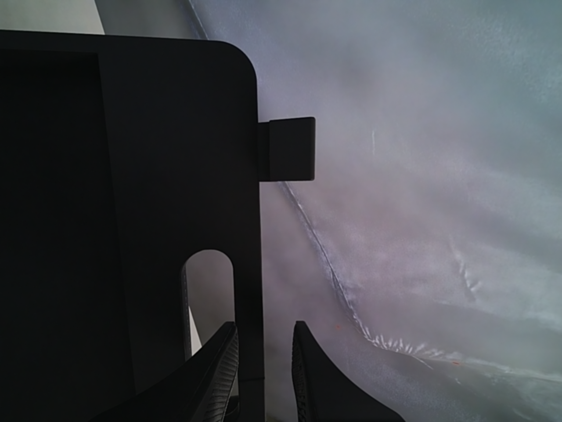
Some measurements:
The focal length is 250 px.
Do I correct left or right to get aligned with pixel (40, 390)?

Left

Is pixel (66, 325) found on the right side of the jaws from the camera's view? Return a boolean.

False

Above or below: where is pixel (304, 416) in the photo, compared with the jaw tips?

Below

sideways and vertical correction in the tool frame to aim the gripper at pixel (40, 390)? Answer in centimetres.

Left 12.2 cm; down 3.4 cm

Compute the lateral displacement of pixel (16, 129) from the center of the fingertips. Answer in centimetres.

Left 11.5 cm

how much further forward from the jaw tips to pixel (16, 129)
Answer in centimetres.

Roughly 1.0 cm

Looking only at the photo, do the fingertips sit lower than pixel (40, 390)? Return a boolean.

False

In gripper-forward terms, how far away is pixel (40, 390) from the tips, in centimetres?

Roughly 0.8 cm

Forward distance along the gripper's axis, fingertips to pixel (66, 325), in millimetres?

Roughly 11 mm

